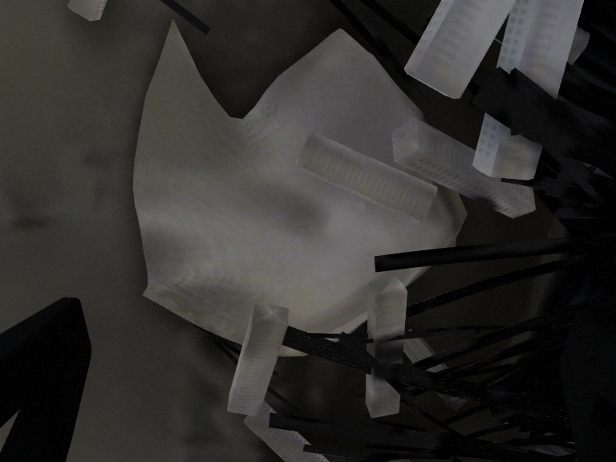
What's the depth of the spot at 196,241 in this frame? Use centimetres. -> Roughly 15.7 centimetres.
Less than 40 centimetres between the lens and the spot at 317,183? (yes/no) -> yes
i need the depth for the spot at 589,74
Use centimetres. -> Maybe 12.6 centimetres.
Compute the depth of the spot at 478,248 in camera coordinates. Use centimetres. -> About 12.6 centimetres from the camera.
Work out how far the spot at 542,330 is from the spot at 81,354. Use centimetres. -> 9.4 centimetres
